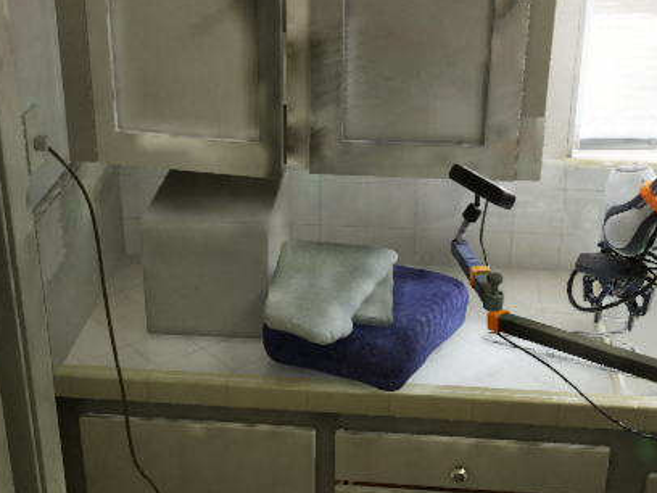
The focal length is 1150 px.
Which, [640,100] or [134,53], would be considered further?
[640,100]

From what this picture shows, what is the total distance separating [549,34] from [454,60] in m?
0.174

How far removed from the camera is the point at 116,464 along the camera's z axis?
228.5cm

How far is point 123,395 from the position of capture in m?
2.141

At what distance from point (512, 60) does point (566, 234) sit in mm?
608

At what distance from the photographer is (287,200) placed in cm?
256.1

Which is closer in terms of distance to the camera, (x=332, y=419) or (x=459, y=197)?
(x=332, y=419)

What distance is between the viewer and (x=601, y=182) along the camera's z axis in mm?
2542

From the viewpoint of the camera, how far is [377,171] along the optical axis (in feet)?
7.331

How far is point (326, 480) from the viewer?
7.461ft

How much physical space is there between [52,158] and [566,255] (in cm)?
116.9

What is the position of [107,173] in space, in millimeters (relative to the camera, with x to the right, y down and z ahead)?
(-493, -163, 2532)

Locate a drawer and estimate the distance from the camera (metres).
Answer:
(525, 468), 2.196 metres

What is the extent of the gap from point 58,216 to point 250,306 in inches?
16.76

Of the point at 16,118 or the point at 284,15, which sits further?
the point at 284,15

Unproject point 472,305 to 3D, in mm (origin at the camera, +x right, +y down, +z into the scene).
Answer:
(310, 127, 2495)

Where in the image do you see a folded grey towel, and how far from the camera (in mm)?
[338, 284], 2242 mm

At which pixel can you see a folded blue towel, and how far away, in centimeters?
(366,350), 215.0 centimeters

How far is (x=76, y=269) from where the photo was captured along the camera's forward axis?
2.330 meters

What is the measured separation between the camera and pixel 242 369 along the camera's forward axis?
2.250 metres
